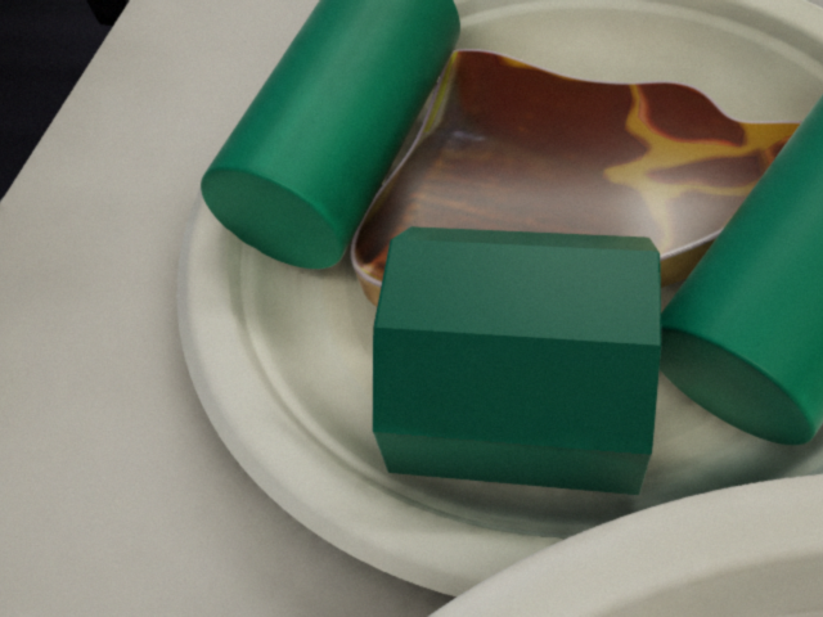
1. 27 mm wide hole, the green eight sided block at 495,359 pass or not
Write 1 for yes and 0 for no.
0
2. Say the depth of the green cylinder at 781,315. Use mm.
~123 mm
3. Looking at this photo, what's the depth of the green eight sided block at 495,359, in mm?
~119 mm
